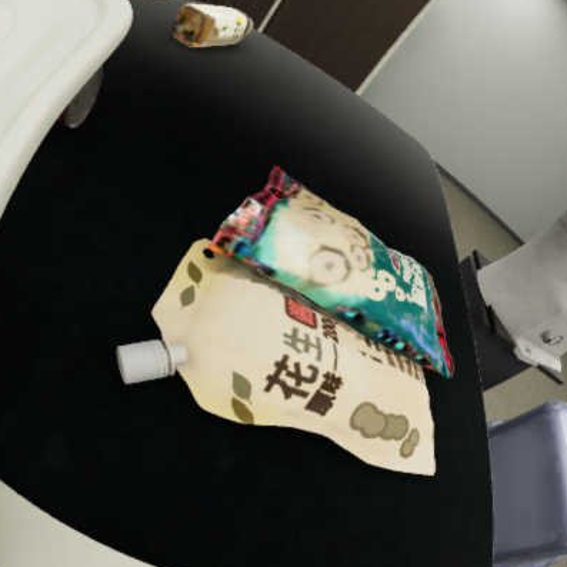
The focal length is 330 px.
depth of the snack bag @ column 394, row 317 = 0.197 metres
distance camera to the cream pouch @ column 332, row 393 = 0.162 metres
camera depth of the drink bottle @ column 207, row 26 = 0.346 metres
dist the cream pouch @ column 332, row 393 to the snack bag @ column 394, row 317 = 0.067 metres
